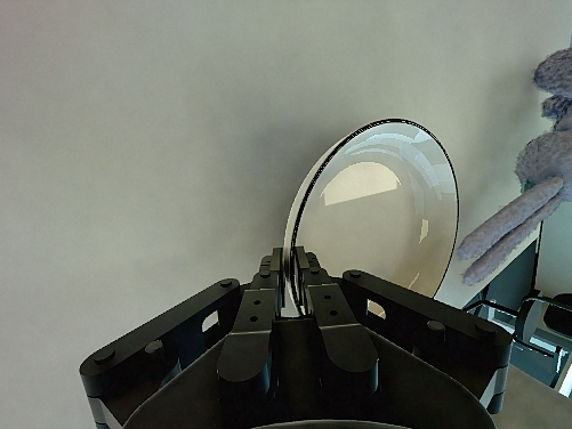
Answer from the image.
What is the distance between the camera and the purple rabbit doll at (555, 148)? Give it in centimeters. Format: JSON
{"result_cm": 30.2}
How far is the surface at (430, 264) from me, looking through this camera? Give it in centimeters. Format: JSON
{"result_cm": 23.0}
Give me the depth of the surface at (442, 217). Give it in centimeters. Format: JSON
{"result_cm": 22.4}
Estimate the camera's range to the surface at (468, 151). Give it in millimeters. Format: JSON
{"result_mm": 337}
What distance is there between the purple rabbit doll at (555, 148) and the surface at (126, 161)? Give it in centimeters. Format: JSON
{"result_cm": 47.6}
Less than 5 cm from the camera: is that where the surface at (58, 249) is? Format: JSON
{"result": false}
